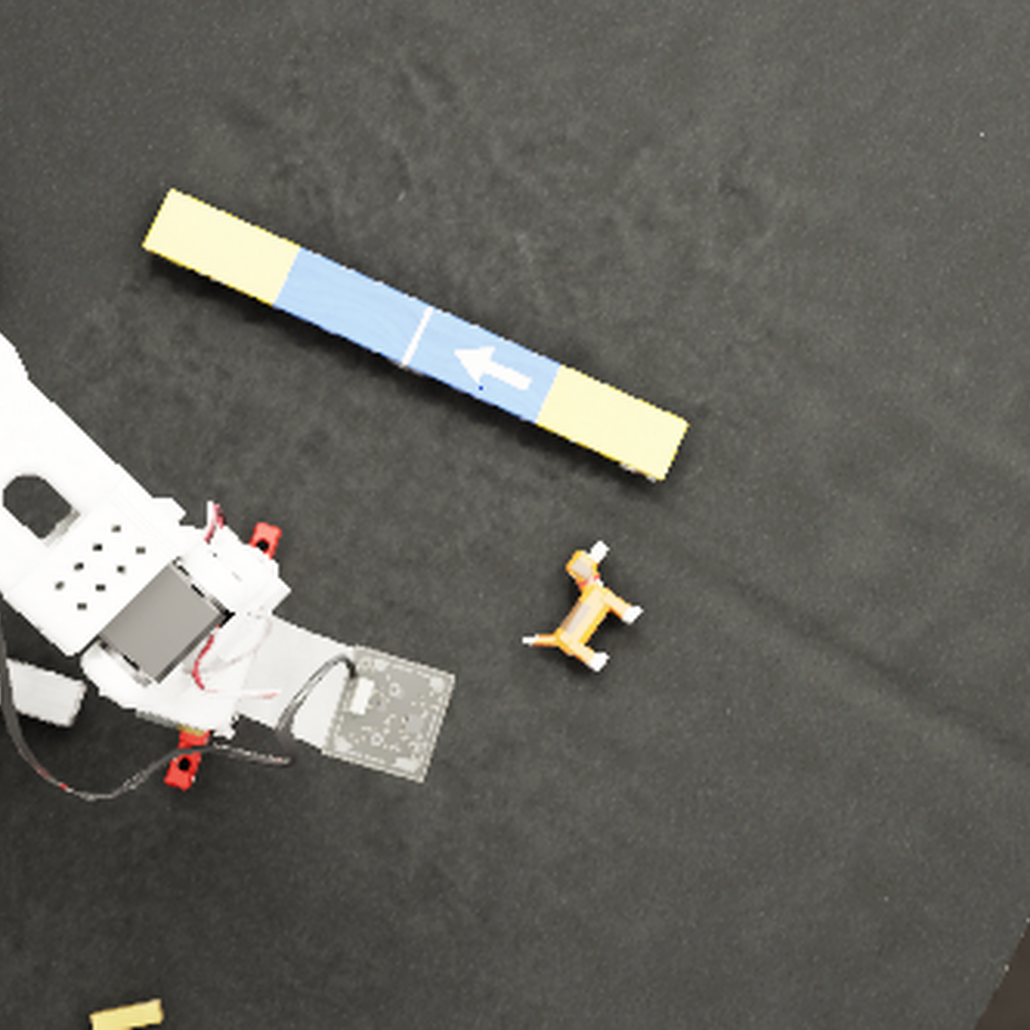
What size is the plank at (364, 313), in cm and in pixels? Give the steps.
True span ≈ 22.9 cm
Opposite edges: (156, 219), (673, 452)
Apparent span = √((673 - 156)² + (452 - 219)²) = 567 px
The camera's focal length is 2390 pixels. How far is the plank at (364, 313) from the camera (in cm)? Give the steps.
Depth = focal length · true span / apparent span = 2390 · 22.9 / 567 = 96.5 cm
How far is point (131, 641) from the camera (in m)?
0.748
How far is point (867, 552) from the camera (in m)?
1.000
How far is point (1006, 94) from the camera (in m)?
1.028
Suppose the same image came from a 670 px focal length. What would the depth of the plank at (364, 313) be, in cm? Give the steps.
Depth = focal length · true span / apparent span = 670 · 22.9 / 567 = 27.1 cm
